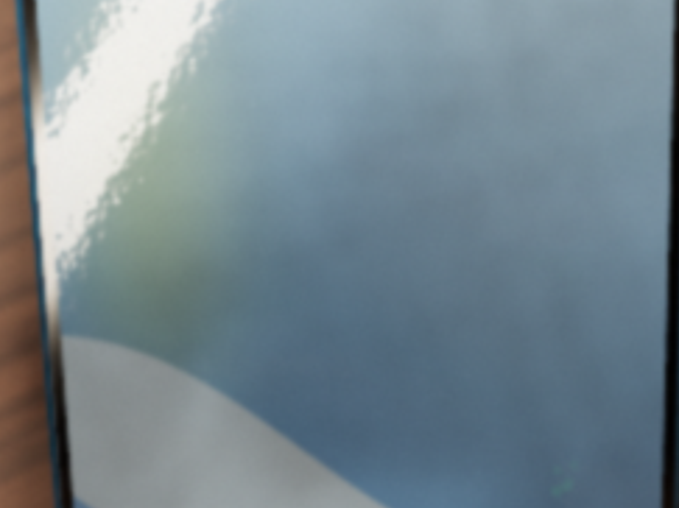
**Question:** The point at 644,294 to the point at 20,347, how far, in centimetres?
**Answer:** 7.6

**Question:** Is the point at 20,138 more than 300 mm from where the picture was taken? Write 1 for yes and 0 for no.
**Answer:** 0

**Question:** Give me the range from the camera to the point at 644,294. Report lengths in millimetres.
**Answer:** 160

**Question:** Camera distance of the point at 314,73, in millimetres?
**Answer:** 157

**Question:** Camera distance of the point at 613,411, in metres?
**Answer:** 0.163

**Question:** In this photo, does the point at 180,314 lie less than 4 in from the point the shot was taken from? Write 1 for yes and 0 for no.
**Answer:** 0

